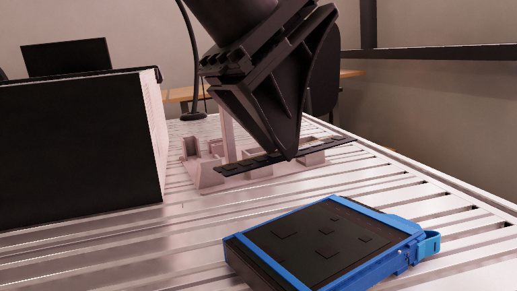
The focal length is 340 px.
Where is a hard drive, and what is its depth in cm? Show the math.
Pixel: (285, 245)
Edges: (222, 242), (440, 242)
Size in pixels = 440 - 222 = 218 px
True size ≈ 18.9 cm
Depth = focal length · true size / size in pixels = 340 · 18.9 / 218 = 29.5 cm
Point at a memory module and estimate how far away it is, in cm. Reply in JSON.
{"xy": [256, 164], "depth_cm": 27.6}
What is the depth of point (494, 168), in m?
1.748
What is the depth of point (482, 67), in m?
1.714
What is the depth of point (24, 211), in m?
0.426
